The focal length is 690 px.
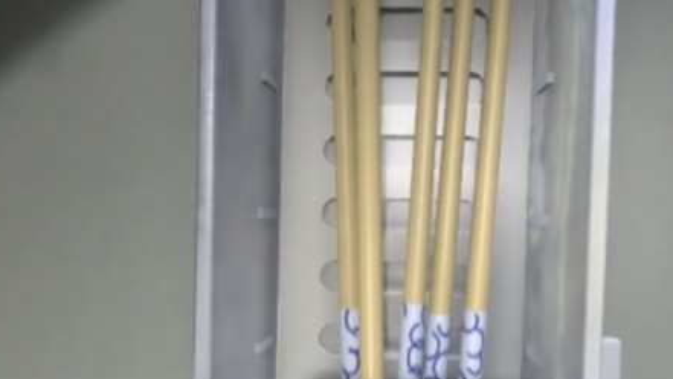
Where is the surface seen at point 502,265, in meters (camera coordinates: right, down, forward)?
(0.051, 0.024, 0.210)

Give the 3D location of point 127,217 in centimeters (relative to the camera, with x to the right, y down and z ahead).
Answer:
(-6.9, 1.0, 23.1)

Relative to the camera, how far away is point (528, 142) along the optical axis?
0.211m

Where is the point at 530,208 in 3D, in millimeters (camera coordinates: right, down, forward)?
(60, 6, 214)

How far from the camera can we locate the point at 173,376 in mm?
227

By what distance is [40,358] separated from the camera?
0.764ft

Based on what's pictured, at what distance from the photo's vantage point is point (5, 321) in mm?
235

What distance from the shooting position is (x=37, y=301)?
0.234 meters

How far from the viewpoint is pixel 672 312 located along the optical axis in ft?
0.689

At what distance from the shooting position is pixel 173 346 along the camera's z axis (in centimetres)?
22.8

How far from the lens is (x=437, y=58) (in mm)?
210

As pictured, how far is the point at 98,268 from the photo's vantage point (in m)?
0.232

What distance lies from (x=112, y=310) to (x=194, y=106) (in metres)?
0.073
